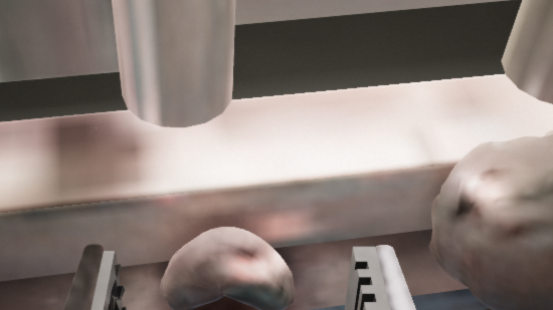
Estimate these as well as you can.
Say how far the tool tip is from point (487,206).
5.0 cm

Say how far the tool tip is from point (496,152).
5.9 cm

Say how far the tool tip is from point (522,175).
5.8 cm

